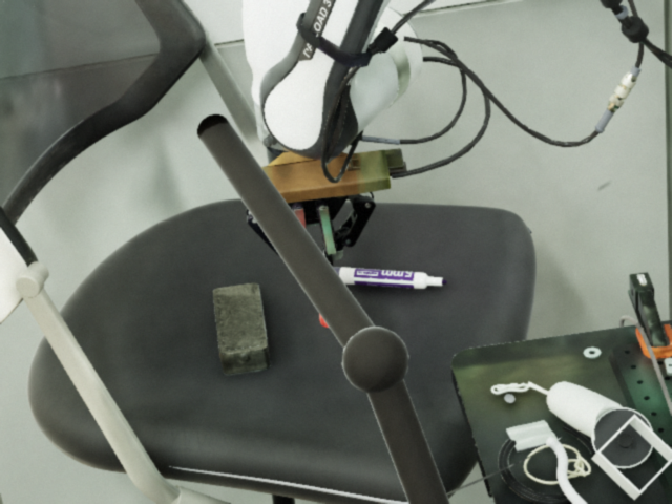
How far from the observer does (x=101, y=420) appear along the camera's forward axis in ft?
6.589

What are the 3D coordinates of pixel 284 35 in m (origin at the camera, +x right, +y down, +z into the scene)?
(-0.049, -0.206, 1.981)

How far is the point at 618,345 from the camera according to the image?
1.976m

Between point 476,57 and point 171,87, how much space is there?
367 millimetres

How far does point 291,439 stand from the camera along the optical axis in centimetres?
202.4

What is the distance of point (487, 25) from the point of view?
2488 mm

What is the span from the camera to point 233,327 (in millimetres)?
2159

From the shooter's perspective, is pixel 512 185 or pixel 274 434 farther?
pixel 512 185

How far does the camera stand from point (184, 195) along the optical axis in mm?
2546

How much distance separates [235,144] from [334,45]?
0.675 ft

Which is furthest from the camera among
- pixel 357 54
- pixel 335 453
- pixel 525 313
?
pixel 525 313

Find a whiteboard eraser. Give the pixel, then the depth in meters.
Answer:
[245,299], 2.201 meters

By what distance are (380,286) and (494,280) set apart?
12.2cm

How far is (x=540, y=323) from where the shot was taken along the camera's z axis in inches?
107.57

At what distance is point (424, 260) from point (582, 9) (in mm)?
421

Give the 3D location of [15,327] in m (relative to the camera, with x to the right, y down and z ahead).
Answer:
(-0.401, 0.094, 2.607)

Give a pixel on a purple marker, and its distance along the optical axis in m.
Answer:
(425, 280), 2.223 m

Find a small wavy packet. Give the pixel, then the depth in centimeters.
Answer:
(525, 437), 187.9 centimeters

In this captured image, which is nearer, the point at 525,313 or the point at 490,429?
the point at 490,429

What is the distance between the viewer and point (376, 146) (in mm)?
2552

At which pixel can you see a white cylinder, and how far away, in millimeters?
[608,429], 1845 millimeters
